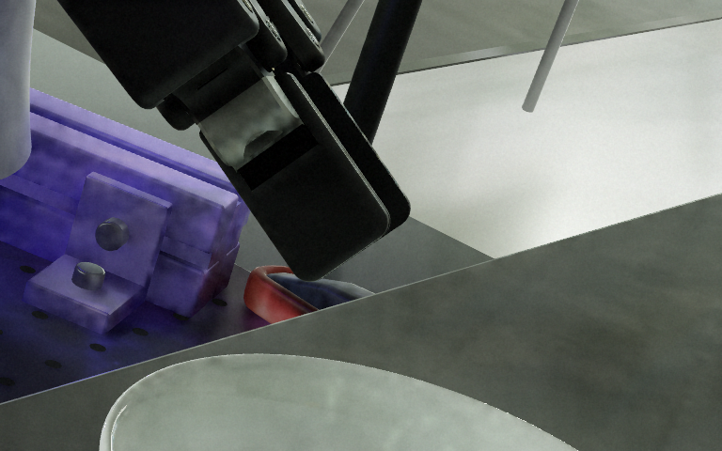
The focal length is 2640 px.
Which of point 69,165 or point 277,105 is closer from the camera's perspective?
point 277,105

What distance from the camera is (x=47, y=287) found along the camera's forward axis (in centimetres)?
90.7

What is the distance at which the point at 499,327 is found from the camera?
73.5cm

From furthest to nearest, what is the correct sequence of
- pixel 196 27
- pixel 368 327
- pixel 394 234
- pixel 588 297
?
pixel 394 234 → pixel 588 297 → pixel 368 327 → pixel 196 27

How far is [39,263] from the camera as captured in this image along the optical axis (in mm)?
943

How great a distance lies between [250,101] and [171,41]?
23mm

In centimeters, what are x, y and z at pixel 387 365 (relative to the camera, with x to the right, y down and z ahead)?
(0.7, 3.6, 68.8)

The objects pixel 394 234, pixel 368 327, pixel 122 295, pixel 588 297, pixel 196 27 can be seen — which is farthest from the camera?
pixel 394 234

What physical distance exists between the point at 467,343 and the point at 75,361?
0.20 meters

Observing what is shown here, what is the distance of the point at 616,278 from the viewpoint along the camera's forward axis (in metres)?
0.80

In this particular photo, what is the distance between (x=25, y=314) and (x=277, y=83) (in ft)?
1.31

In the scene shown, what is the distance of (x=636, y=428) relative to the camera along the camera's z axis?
698mm

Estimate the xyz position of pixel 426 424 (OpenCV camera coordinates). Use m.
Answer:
(0.014, 0.042, 0.552)

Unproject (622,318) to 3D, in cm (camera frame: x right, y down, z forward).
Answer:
(7.6, 2.7, 76.9)

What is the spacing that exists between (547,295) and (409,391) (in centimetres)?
22.0

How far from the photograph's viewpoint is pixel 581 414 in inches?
27.40

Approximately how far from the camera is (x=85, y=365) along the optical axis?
0.88m

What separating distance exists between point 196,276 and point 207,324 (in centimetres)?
1.9

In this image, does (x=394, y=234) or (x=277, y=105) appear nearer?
(x=277, y=105)

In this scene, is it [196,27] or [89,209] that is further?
[89,209]

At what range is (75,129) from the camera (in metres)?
0.95

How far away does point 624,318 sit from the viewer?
2.525ft
